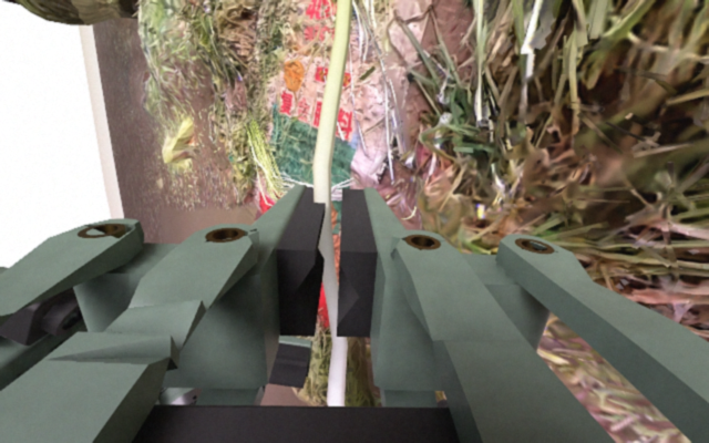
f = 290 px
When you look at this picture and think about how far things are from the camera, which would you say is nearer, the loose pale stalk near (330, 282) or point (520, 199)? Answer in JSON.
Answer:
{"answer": "loose pale stalk near (330, 282)"}
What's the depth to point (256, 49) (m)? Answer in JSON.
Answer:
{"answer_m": 0.893}
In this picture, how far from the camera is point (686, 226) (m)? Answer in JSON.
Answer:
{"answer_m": 0.235}
